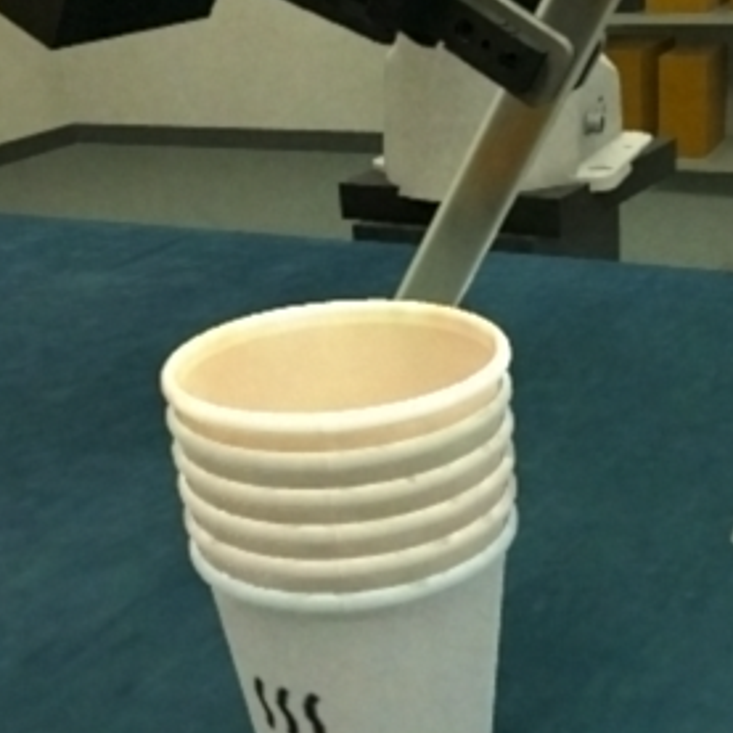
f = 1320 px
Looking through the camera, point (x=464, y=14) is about 40.8 cm away.
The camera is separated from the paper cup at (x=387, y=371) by 32.4 cm.
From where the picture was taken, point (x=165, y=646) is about 42.0 cm away.
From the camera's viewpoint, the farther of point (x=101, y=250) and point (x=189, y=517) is point (x=101, y=250).
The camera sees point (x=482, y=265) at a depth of 80.2 cm.
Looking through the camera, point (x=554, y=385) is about 60.6 cm away.
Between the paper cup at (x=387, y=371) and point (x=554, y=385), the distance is 29.4 cm.
